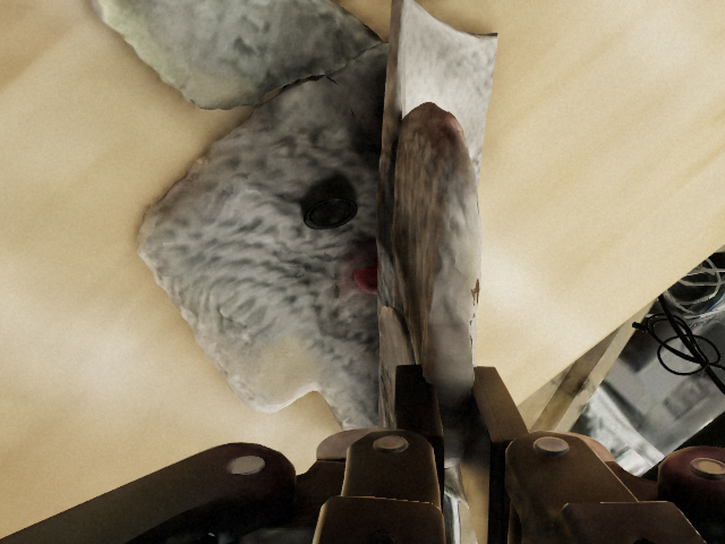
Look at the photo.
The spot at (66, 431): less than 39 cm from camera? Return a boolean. true
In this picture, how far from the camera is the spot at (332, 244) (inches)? around 8.2 in
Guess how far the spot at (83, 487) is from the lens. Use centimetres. around 23.6 cm
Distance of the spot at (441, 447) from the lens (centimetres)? around 9.4 cm
